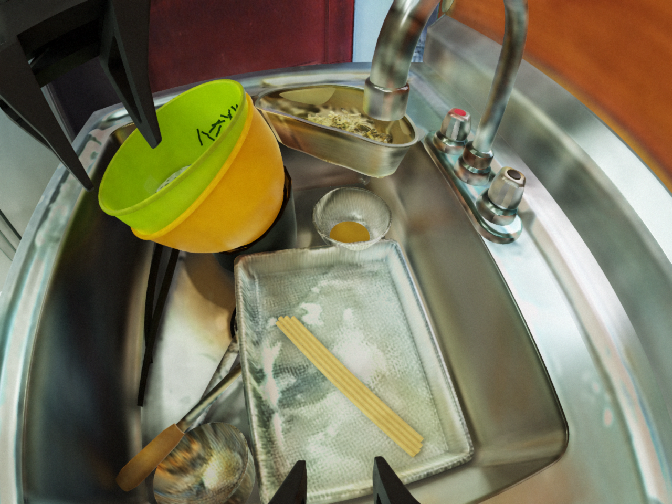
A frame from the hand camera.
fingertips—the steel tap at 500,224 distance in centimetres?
approximately 22.9 centimetres

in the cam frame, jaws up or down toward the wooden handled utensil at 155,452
down

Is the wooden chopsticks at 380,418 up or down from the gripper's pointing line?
down

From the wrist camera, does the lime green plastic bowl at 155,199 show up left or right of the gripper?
left

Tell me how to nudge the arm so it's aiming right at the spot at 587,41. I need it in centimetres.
24.2 centimetres right; 26.5 centimetres up

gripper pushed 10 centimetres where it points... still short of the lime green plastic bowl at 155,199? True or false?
true

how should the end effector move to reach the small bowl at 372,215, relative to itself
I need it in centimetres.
5.5 centimetres right; 6.0 centimetres up; 41.0 centimetres forward

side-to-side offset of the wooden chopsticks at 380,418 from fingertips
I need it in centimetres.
4.7 centimetres right

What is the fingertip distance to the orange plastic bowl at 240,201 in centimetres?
approximately 27.1 centimetres

